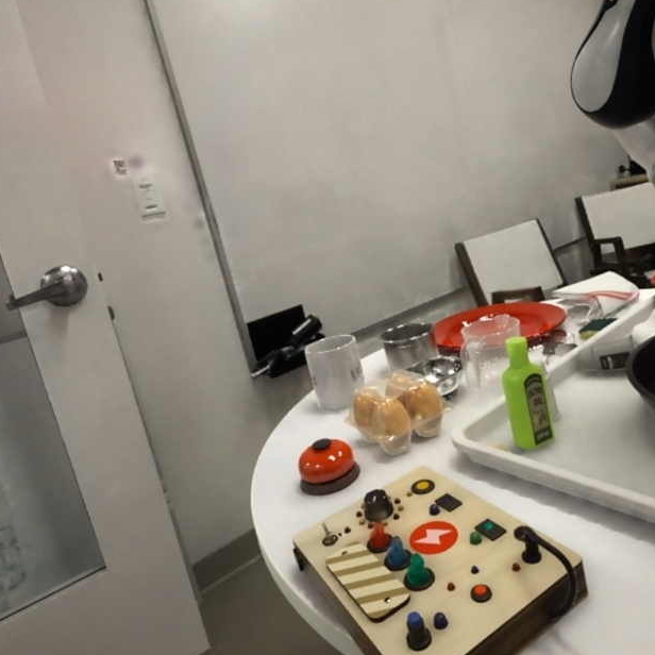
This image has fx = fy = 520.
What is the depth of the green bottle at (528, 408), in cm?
55.2
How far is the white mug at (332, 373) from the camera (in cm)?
78.5
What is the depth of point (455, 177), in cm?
217.8
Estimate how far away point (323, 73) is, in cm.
181.4
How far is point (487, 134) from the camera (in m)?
2.294
